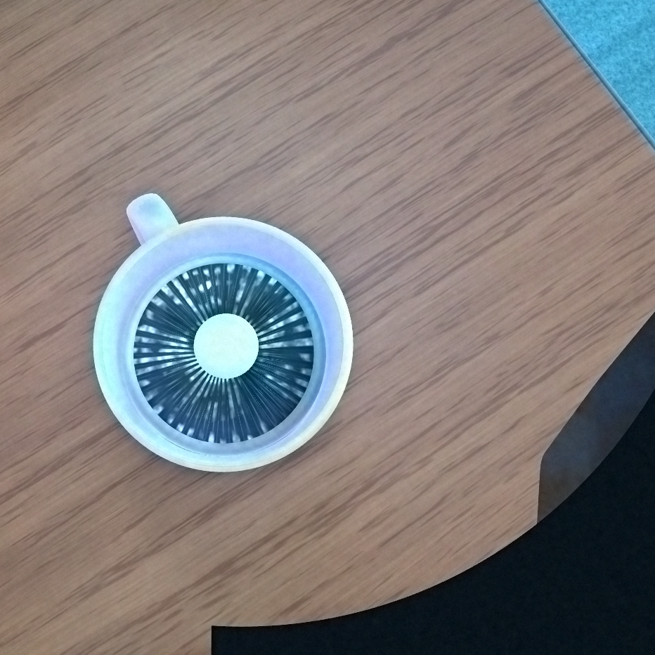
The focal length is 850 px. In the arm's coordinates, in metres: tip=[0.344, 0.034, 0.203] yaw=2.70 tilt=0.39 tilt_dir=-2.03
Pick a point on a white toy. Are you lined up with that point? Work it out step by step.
White toy: at (250, 360)
Spot straight below the gripper: (229, 507)
Error right in the image ≈ 0.005 m
Error up in the image ≈ 0.028 m
Image right, in the arm's axes = (cos(yaw), sin(yaw)) = (cos(2.70), sin(2.70)) = (-0.904, 0.427)
Image up, in the arm's axes = (-sin(yaw), cos(yaw)) = (-0.427, -0.904)
Move = error right · image right + error up · image up = 0.005 · (-0.904, 0.427) + 0.028 · (-0.427, -0.904) = (-0.016, -0.023) m
New position = tip + move = (0.344, 0.034) + (-0.016, -0.023) = (0.328, 0.011) m
Length of the move = √((-0.016)² + (-0.023)²) = 0.028 m
Lined up (within 0.02 m)? 0.028 ≥ 0.02, so no
